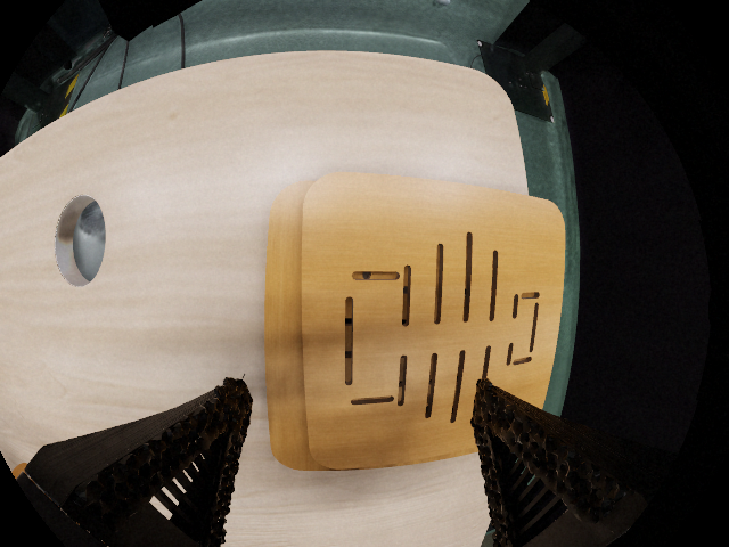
> Point (499, 40) vs the orange brown wooden slotted board at pixel (376, 430), which is nearer the lens?
The orange brown wooden slotted board at pixel (376, 430).
> How far does the camera sit from point (507, 342)? I need it in centimetres. A rough figure will do.
Approx. 13cm.
> At what distance from the camera does point (239, 233) appear? I need it in centimetres. A rough figure will do.
Approx. 11cm.
> What is the depth value of point (591, 359)? I need it in centimetres. A rough figure will do.
Approx. 80cm.
> What's the distance to point (252, 268) from the camera position? I need it in centimetres. A rough figure will do.
Approx. 11cm.
